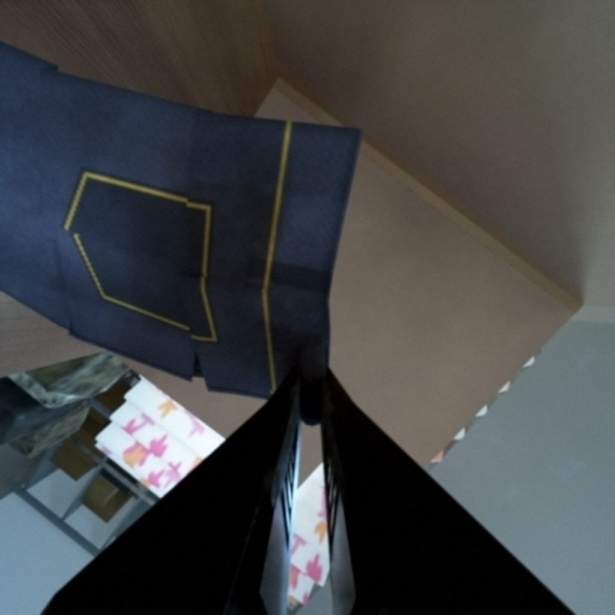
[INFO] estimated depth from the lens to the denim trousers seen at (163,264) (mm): 95
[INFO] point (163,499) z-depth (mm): 29
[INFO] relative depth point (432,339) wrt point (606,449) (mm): -586
